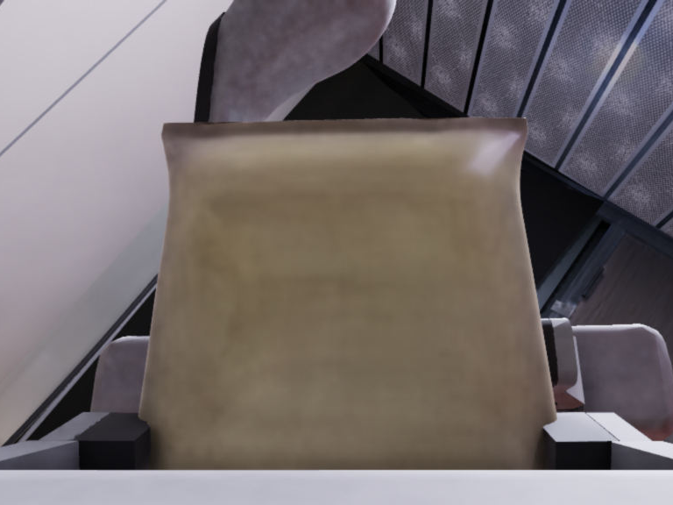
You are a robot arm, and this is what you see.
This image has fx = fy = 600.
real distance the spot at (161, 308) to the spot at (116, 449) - 2.6 cm
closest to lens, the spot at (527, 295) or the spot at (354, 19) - The spot at (527, 295)
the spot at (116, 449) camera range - 9.1 cm
